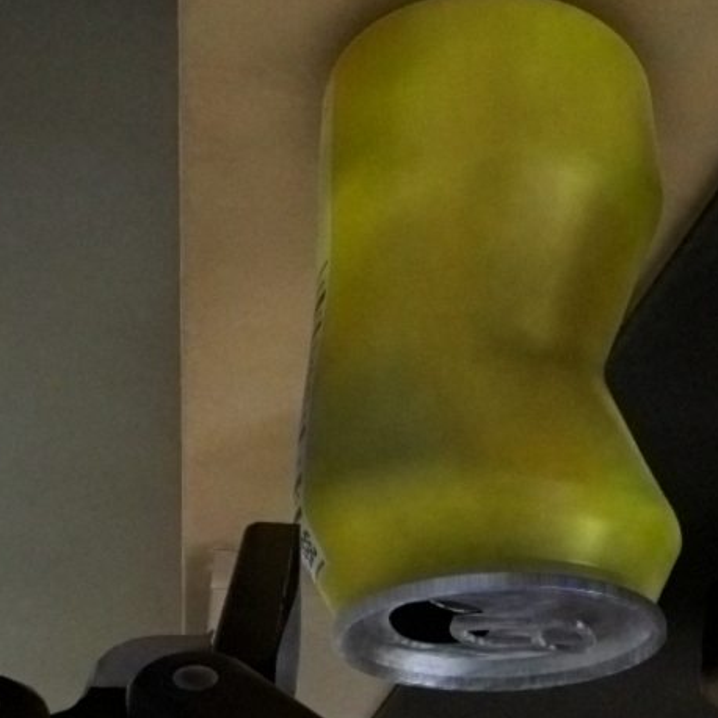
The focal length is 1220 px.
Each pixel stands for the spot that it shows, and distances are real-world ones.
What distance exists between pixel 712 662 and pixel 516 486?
27.7 cm

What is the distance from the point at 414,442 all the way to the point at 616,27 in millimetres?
110

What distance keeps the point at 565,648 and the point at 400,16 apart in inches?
4.68

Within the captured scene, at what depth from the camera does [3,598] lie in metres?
0.758

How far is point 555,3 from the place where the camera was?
228 millimetres

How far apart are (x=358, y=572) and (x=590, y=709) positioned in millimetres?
468

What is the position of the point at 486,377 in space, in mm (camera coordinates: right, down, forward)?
(20, 3, 190)

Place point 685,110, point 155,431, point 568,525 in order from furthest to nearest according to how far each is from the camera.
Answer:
point 155,431 > point 685,110 > point 568,525

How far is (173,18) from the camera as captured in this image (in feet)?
3.348

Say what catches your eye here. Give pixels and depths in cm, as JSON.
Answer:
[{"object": "yellow drink can", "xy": [469, 339], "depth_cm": 19.4}]

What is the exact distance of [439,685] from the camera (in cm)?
21.5

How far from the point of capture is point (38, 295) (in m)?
0.871

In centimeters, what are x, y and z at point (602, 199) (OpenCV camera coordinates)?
(4.3, -2.8, 21.4)

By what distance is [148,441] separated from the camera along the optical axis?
2.703 feet

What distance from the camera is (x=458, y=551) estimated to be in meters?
0.177

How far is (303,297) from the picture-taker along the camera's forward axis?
0.331 metres

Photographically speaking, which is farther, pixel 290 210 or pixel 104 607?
pixel 104 607

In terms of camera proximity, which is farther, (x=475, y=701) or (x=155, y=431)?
(x=155, y=431)
